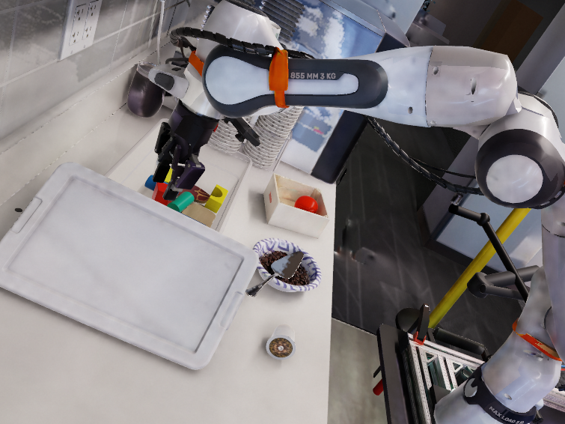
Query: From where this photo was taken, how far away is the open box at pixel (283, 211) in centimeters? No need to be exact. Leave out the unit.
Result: 109
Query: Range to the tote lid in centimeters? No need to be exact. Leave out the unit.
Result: 69
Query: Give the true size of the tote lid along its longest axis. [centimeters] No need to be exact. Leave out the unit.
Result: 34
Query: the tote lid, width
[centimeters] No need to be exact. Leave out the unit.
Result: 21
